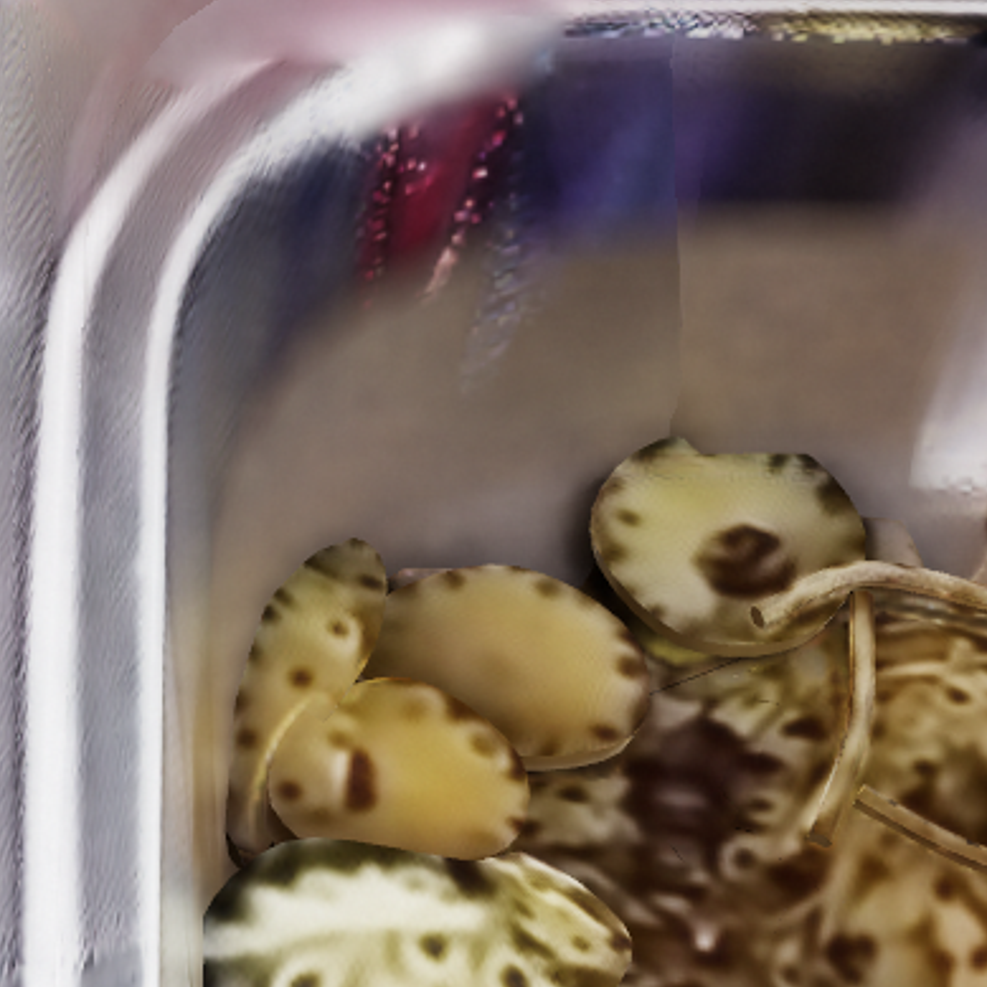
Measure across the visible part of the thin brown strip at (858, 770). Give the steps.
Real size ≈ 5.7 cm
Edge pixels: (736, 817), (956, 734)
Apparent size = √((956 − 736)² + (817 − 734)²) = 235 px
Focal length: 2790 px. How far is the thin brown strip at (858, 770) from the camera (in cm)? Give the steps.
Depth = focal length × real size ÷ apparent size = 2790 × 5.7 ÷ 235 = 67.7 cm
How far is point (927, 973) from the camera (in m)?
0.621
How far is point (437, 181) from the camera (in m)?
0.601
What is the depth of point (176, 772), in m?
0.498
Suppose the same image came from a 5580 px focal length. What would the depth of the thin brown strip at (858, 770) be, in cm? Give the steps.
Depth = focal length × real size ÷ apparent size = 5580 × 5.7 ÷ 235 = 135.3 cm
